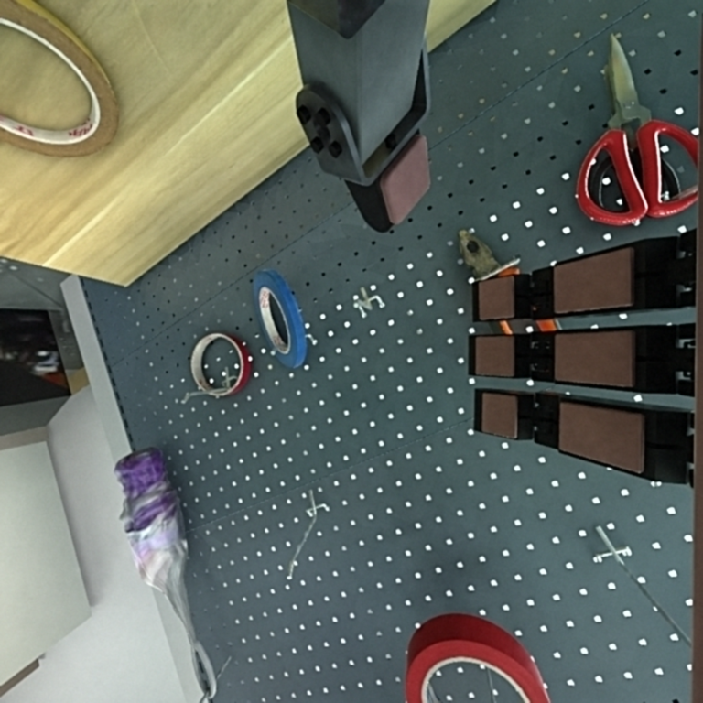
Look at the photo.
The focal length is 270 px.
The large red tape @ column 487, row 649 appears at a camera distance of 20.7 cm.
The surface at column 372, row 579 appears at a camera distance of 32.3 cm.
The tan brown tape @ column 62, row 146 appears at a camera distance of 24.2 cm.
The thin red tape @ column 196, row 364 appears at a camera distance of 39.4 cm.
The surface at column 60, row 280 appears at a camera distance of 112.8 cm.
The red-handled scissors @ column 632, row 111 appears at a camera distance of 23.6 cm.
